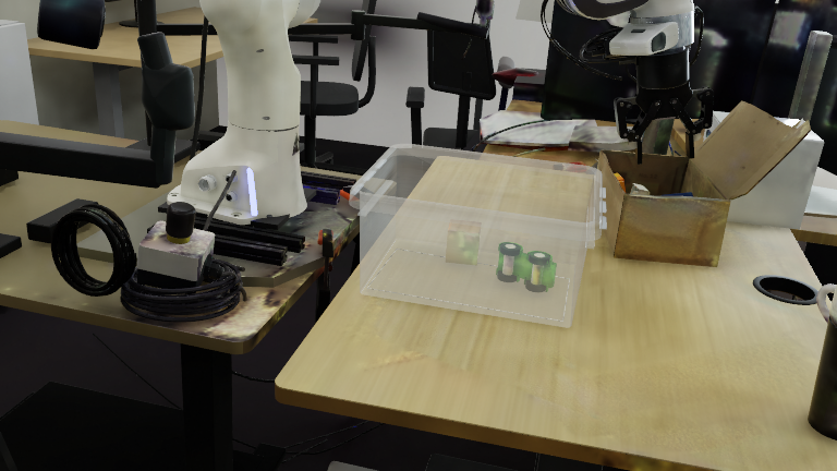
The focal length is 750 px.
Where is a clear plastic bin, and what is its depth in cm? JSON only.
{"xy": [510, 266], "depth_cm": 93.9}
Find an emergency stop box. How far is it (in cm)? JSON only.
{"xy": [184, 254], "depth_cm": 92.2}
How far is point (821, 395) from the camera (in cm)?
78.0
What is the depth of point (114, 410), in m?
1.701
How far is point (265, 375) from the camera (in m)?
2.242
